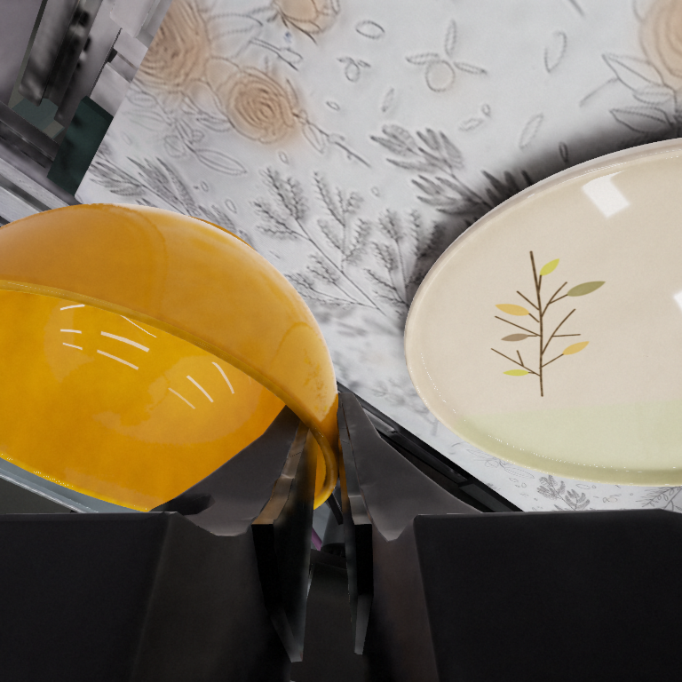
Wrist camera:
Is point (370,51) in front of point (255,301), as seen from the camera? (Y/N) N
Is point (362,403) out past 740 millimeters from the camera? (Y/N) N
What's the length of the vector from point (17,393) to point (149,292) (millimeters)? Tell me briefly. A straight line from point (17,393) to point (149,292) would be 96 millimeters long.
